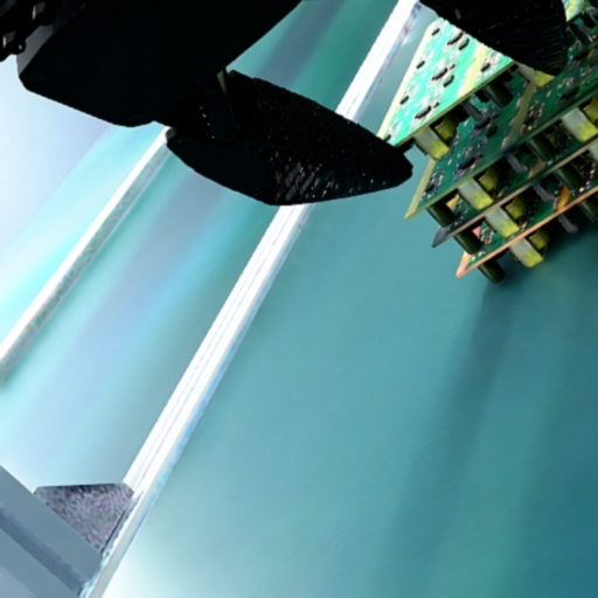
Q1. Which is nearest the camera out of the spot at (190,172) and the spot at (122,172)? Format: JSON
A1. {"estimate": "spot at (190,172)"}

Q2. i need the depth for the spot at (343,477)
[inches] Format: JSON
A2. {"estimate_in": 20.6}

Q3. What's the depth to the spot at (220,19) (inches)? Format: JSON
A3. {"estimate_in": 15.7}

Q4. Depth check: which is nearer the camera, the spot at (285,192) or the spot at (164,210)? Format: JSON
A4. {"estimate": "spot at (285,192)"}

Q5. How far apart, point to point, are the spot at (122,172) and the spot at (285,192) (inches)? Format: JSON
A5. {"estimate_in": 43.7}

